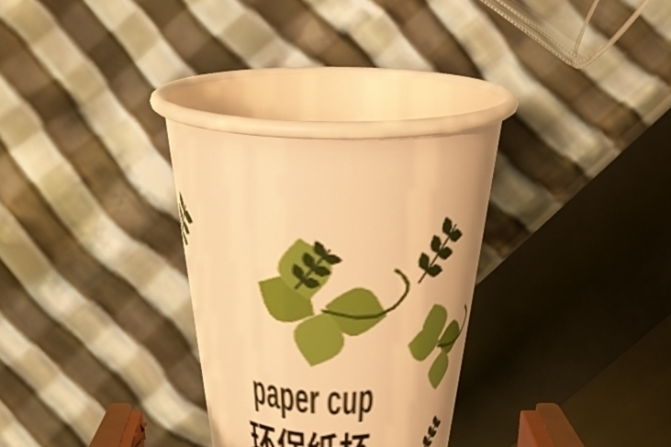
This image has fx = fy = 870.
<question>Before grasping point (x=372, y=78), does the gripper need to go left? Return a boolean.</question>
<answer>False</answer>
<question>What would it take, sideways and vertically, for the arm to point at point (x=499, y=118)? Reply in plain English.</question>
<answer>To center point (x=499, y=118) on the tool axis, the gripper moves 2.9 centimeters to the right and 6.2 centimeters up.</answer>
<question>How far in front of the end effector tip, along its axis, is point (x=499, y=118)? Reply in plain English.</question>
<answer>The along-axis distance from the fingertips to point (x=499, y=118) works out to 0.6 centimeters.</answer>
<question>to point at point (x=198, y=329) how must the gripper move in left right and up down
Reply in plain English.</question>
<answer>To point right at point (x=198, y=329), I need to shift 2.7 centimeters to the left and 1.5 centimeters up.</answer>
